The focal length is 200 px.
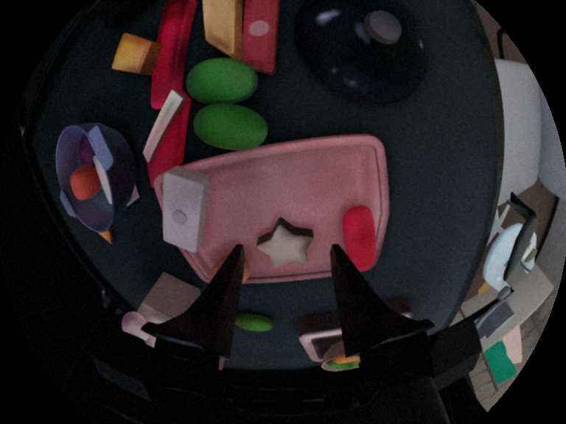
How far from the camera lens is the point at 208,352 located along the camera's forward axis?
7.6 cm

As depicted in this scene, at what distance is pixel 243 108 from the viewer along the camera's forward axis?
12.7 cm

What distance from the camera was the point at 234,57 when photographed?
113 mm

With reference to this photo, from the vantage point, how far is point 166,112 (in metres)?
0.133

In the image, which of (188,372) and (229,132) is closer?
(188,372)

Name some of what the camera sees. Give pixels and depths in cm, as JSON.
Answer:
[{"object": "white star", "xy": [292, 250], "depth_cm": 18.3}, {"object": "black pot lid", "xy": [376, 33], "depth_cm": 8.0}, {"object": "green ellipsoid", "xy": [245, 131], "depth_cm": 12.8}, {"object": "flat red slab", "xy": [165, 149], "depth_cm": 15.6}, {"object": "white block", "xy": [183, 193], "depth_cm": 15.0}]

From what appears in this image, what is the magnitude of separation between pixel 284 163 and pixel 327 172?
0.037m

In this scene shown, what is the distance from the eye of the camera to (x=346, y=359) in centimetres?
23.8

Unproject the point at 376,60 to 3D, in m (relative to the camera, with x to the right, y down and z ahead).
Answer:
(0.069, -0.112, 0.104)

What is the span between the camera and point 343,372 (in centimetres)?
6.6

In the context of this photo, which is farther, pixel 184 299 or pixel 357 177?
pixel 184 299

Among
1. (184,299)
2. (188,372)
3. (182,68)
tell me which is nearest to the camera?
(188,372)

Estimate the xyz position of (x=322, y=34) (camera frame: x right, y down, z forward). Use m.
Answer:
(0.029, -0.129, 0.101)

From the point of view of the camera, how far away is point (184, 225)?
16.6 centimetres

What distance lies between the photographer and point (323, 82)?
12.8 cm

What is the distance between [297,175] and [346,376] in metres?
0.144

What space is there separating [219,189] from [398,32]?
7.57 inches

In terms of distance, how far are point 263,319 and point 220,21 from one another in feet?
1.150
